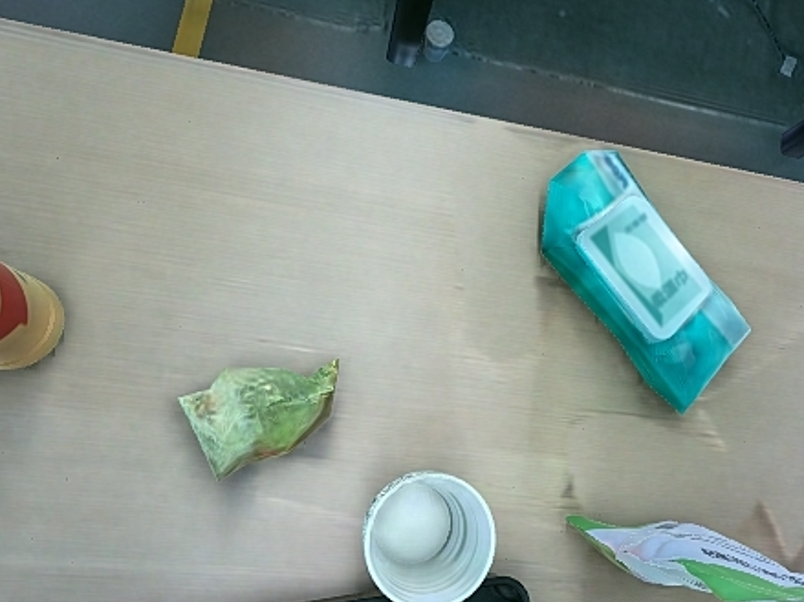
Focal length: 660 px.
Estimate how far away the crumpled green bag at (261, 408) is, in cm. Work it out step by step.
Physical span ≈ 9.2 cm
Edge pixels: (196, 434), (336, 379)
Apparent span = √((336 − 196)² + (434 − 379)²) = 150 px
Depth = focal length × physical span / apparent span = 660 × 9.2 / 150 = 40.5 cm
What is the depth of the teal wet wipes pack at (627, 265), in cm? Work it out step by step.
Physical span ≈ 18.9 cm
Edge pixels: (558, 174), (712, 376)
Apparent span = √((712 − 558)² + (376 − 174)²) = 254 px
Depth = focal length × physical span / apparent span = 660 × 18.9 / 254 = 49.1 cm
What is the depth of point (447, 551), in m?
0.424
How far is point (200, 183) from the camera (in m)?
0.465
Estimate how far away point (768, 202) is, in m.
0.575
